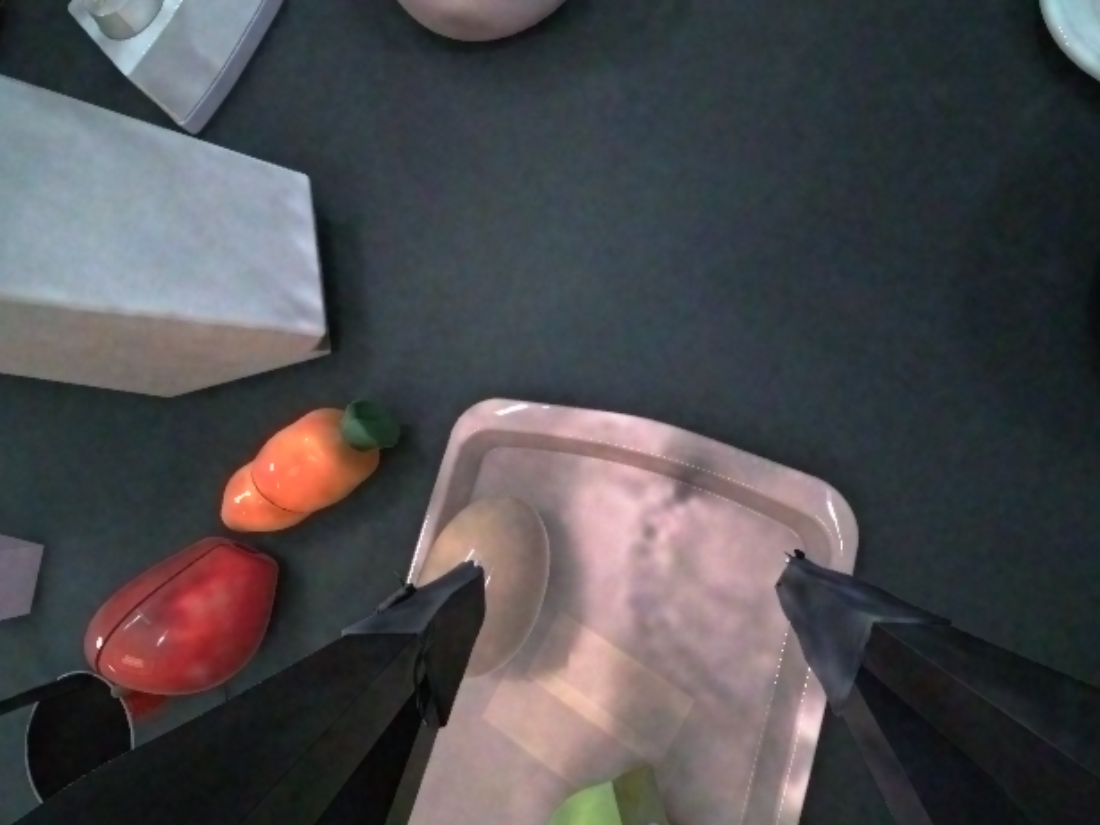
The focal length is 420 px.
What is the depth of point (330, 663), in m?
0.06
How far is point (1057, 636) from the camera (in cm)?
13.4
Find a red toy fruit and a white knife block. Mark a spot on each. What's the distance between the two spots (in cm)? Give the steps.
Red toy fruit: pixel (194, 630), depth ≈ 15.2 cm
White knife block: pixel (9, 244), depth ≈ 11.9 cm
Offset in the image plane ≈ 12.6 cm
Depth offset = 15.2 - 11.9 = 3.3 cm
Straight-line distance = √(offset in the image plane² + depth offset²) = √(12.6² + 3.3²) = 13.0 cm
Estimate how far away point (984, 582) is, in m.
0.14
